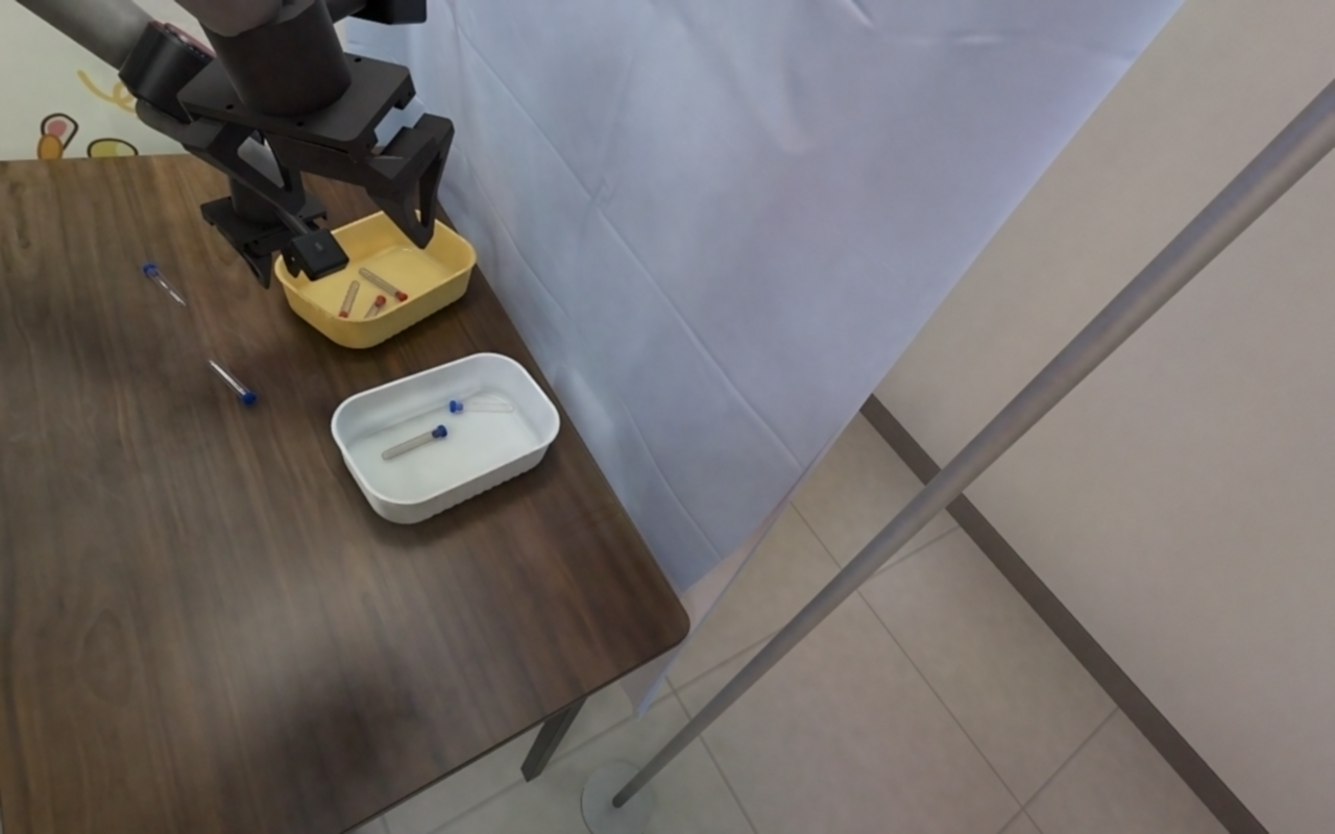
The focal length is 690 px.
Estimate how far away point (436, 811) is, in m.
1.24
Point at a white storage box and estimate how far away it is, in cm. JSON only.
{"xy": [446, 484], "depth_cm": 82.0}
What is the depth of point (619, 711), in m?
1.45
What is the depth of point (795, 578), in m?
1.79
